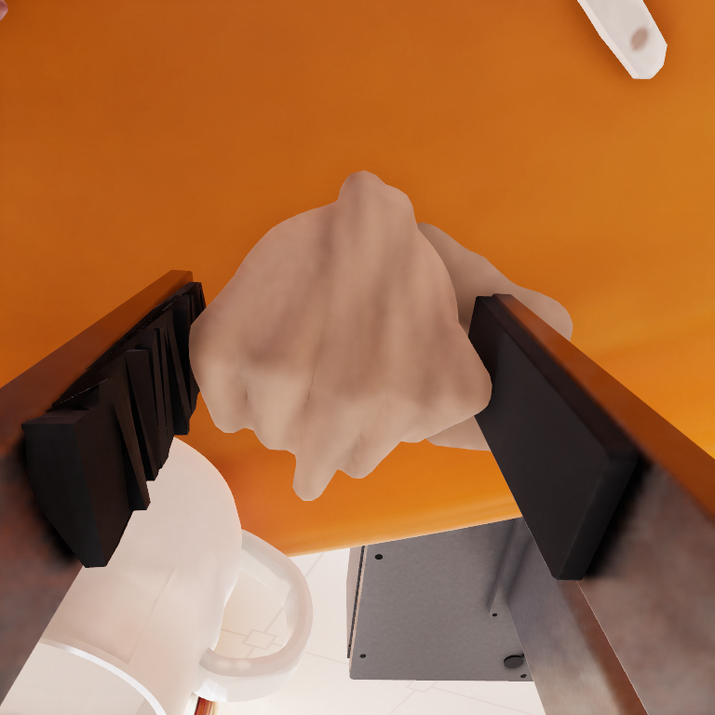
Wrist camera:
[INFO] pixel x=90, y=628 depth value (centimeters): 9
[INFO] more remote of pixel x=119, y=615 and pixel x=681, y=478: pixel x=119, y=615
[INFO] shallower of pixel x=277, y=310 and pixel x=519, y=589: pixel x=277, y=310
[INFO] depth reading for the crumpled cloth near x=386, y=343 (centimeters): 7
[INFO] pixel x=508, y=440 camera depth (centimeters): 6
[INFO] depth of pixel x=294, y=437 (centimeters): 8
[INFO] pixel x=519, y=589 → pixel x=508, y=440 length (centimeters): 54
